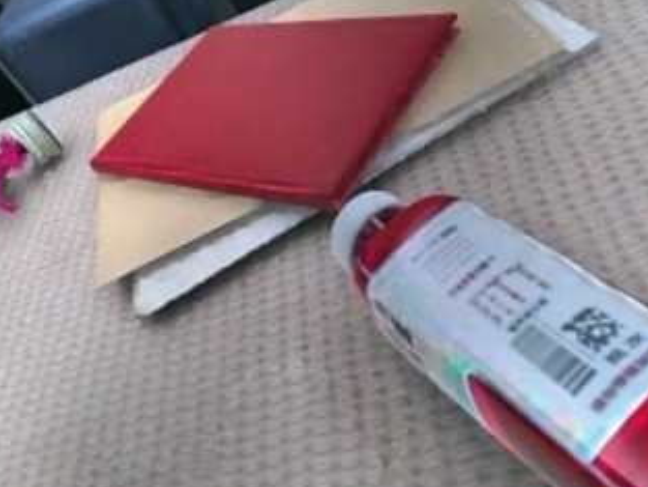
What's the range from the camera to the red book at pixel [268, 81]? Tell me briefly.

Looks like 496 millimetres.

Is point [92, 301] or the red bottle at pixel [481, 301] the nearer one? Reply in plain English.

The red bottle at pixel [481, 301], by the look of it.

what depth is point [332, 299] at
Tell me briefly.

Around 383 millimetres.

Depth-wise, which is further back, point [640, 249] or point [348, 25]? Tell me briefly.

Point [348, 25], by depth.

